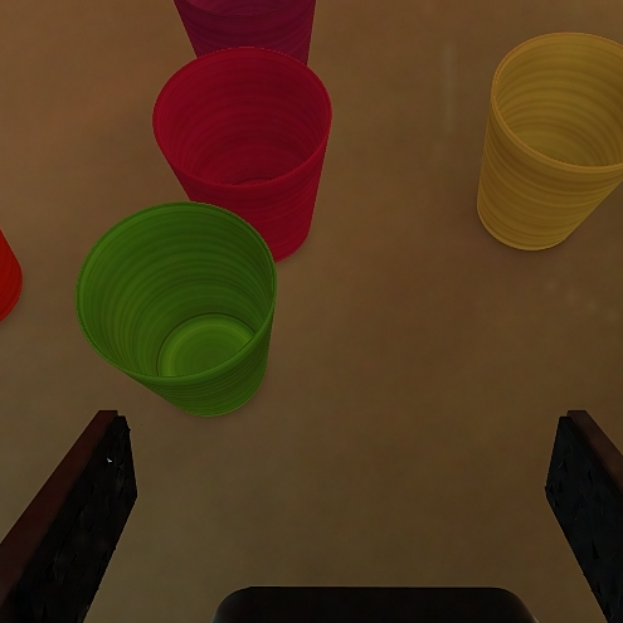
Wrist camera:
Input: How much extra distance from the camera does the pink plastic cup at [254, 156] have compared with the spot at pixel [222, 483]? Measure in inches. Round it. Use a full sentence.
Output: How much farther the pink plastic cup at [254, 156] is than the spot at pixel [222, 483] from the camera: 2 in.
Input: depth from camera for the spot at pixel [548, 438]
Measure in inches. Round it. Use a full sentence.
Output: The spot at pixel [548, 438] has a depth from the camera of 12 in.
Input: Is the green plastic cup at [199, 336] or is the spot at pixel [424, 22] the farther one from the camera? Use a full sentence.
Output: As for the green plastic cup at [199, 336] and the spot at pixel [424, 22], the farther away is the spot at pixel [424, 22].
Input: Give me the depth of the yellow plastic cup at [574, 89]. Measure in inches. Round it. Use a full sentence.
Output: Looking through the camera, the yellow plastic cup at [574, 89] is about 13 in away.
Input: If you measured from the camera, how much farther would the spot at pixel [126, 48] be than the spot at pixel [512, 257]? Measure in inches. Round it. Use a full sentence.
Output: Depth-wise, the spot at pixel [126, 48] exceeds the spot at pixel [512, 257] by 3 in.
